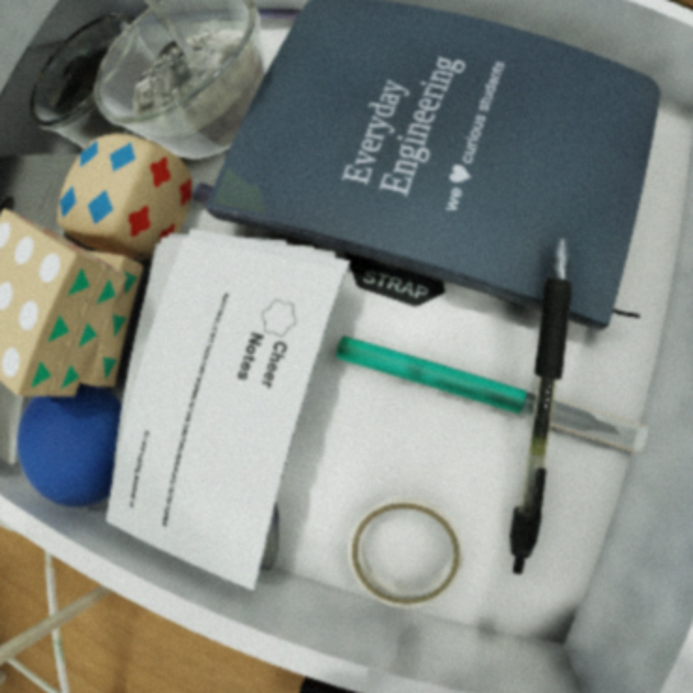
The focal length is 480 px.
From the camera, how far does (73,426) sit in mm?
183

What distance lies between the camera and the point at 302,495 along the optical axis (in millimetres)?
210

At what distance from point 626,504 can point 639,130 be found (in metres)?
0.168

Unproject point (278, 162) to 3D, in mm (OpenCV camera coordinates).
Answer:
(-32, -81, 199)

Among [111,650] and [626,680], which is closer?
[626,680]

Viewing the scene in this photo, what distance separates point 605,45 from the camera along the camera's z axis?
0.182 m

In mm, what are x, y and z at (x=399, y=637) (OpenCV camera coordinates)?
(18, 117, 165)

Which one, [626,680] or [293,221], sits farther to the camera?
[293,221]

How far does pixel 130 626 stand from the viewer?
767mm

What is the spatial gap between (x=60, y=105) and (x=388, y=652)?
0.327 m

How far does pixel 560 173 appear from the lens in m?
0.175

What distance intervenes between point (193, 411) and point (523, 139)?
17.5cm

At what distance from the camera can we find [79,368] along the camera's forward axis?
0.595ft

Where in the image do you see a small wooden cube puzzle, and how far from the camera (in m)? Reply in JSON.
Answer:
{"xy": [122, 205], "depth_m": 0.188}

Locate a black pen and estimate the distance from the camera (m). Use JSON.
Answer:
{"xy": [532, 516], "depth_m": 0.171}

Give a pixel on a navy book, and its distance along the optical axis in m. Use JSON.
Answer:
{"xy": [375, 167], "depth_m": 0.190}

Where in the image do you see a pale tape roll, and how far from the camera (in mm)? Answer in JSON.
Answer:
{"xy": [424, 596], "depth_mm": 172}

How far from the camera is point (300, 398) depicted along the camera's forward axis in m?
0.177

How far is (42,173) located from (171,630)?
82.5 cm

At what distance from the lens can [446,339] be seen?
0.205 m

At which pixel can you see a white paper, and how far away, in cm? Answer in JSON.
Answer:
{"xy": [259, 360], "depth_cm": 18.3}

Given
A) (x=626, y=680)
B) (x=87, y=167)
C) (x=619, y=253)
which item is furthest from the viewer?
(x=87, y=167)
